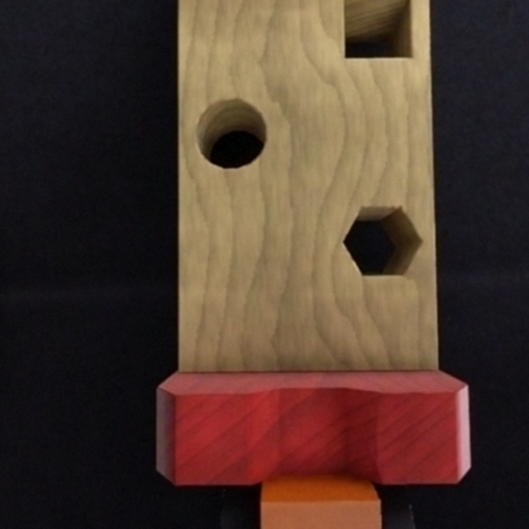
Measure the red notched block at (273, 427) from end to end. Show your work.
Actual span ≈ 5.7 cm
Edges: (156, 428), (469, 427)
Apparent span = √((469 − 156)² + (428 − 427)²) = 313 px
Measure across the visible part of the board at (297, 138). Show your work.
Actual span ≈ 5.8 cm
Edges: (178, 139), (431, 137)
Apparent span = √((431 − 178)² + (139 − 137)²) = 253 px
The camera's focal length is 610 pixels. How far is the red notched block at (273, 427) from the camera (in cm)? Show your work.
Distance = focal length × actual span ÷ apparent span = 610 × 5.7 ÷ 313 = 11.1 cm
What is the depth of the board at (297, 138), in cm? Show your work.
Distance = focal length × actual span ÷ apparent span = 610 × 5.8 ÷ 253 = 14.0 cm
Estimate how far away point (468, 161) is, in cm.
19.6
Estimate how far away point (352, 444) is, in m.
0.112
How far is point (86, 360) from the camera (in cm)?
19.3
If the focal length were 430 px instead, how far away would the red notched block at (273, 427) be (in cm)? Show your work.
Distance = focal length × actual span ÷ apparent span = 430 × 5.7 ÷ 313 = 7.8 cm
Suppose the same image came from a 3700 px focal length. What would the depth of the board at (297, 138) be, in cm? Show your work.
Distance = focal length × actual span ÷ apparent span = 3700 × 5.8 ÷ 253 = 84.8 cm
